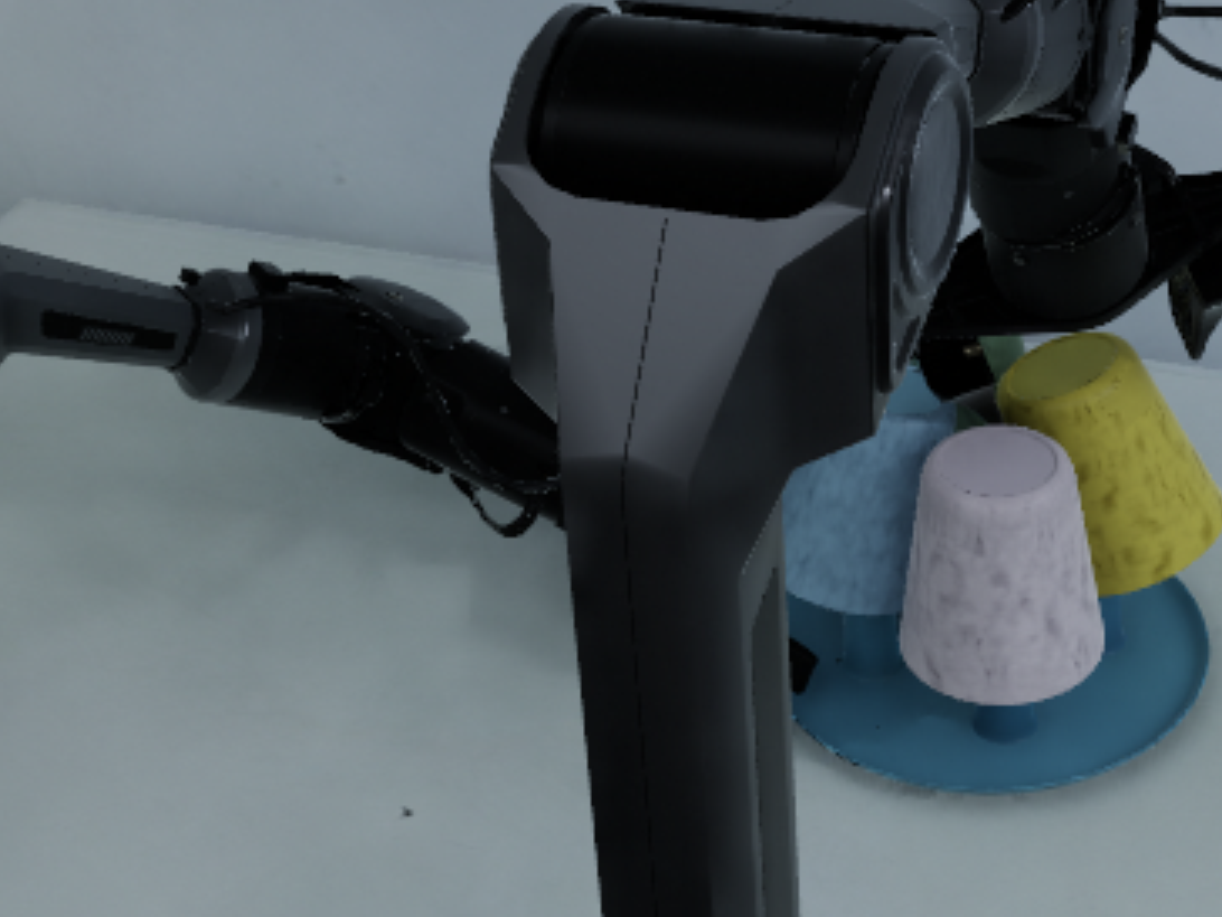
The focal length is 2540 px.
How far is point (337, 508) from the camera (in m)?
1.20
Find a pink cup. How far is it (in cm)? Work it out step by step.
Position in the image: (958, 633)
Opposite edges: (1002, 426), (1002, 705)
Size in the image = 705 - 426 = 279 px
Physical size ≈ 10.6 cm
Distance from the camera = focal length * physical size / size in the image = 2540 * 10.6 / 279 = 96.5 cm
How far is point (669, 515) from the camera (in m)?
0.55
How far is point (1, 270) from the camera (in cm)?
97.6
